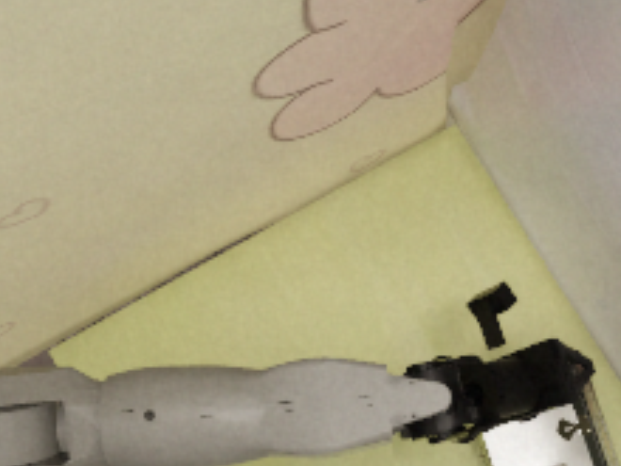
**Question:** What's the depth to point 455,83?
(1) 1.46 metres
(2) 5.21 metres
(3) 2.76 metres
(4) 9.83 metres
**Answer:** (1)

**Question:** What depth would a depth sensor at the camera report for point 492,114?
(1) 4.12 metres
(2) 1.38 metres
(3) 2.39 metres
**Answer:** (2)

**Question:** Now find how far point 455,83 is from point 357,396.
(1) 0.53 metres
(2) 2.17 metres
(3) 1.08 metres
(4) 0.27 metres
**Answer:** (1)

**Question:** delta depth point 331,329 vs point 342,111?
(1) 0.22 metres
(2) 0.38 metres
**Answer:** (1)

